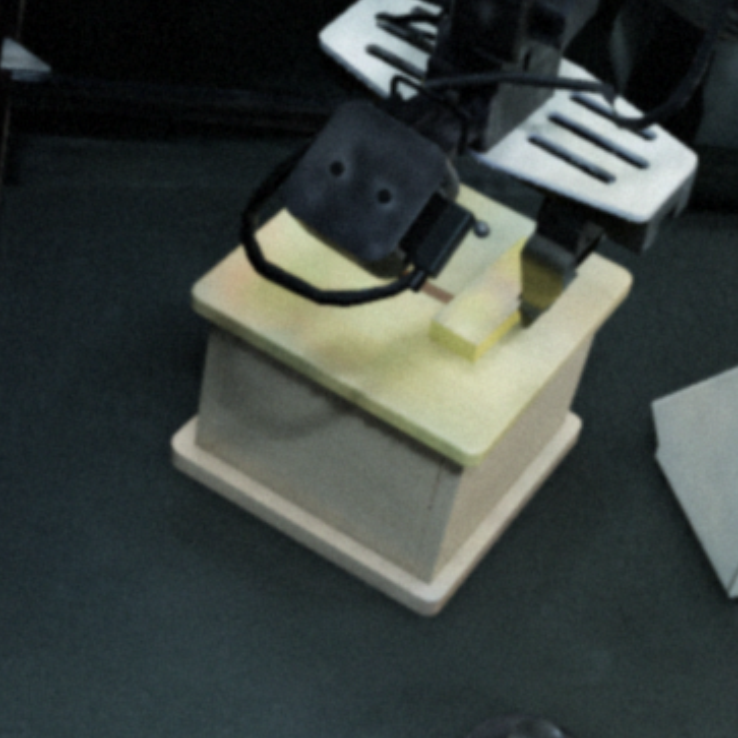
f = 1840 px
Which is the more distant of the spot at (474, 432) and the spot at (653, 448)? spot at (653, 448)
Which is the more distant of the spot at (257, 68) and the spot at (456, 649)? spot at (257, 68)
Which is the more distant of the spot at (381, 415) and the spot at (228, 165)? spot at (228, 165)
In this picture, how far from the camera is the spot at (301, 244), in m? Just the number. 0.834
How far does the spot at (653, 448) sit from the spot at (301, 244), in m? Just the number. 0.221
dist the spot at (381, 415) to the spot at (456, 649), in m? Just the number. 0.121
